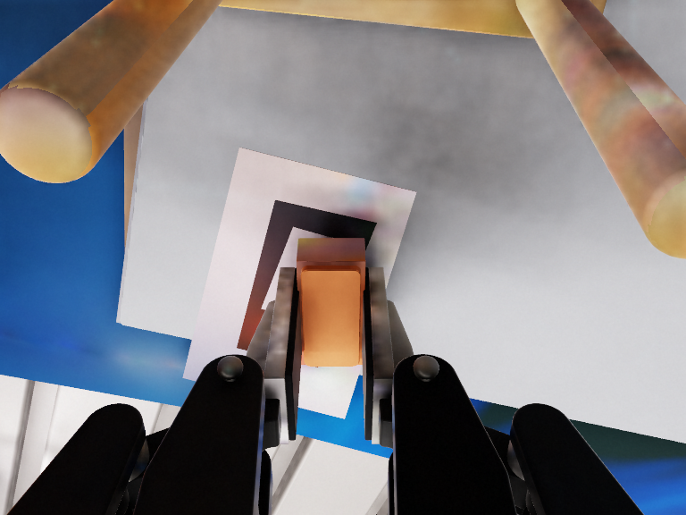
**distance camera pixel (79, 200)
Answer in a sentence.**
Seen from the camera, pixel (79, 200) lies at a depth of 6.9 in.

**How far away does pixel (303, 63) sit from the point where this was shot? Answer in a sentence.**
Judging by eye, pixel (303, 63) is 5.9 in from the camera.

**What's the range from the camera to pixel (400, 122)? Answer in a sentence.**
Relative to the camera, pixel (400, 122) sits at a depth of 6.2 in.

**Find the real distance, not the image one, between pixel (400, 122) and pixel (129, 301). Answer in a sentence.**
The real-world distance between pixel (400, 122) and pixel (129, 301) is approximately 3.4 in.

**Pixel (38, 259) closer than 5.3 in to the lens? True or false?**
False

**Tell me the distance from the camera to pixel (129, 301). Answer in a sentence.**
From the lens, pixel (129, 301) is about 7.3 in away.

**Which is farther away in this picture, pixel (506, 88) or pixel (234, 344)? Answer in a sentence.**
Depth comparison of pixel (506, 88) and pixel (234, 344): the farther is pixel (234, 344).

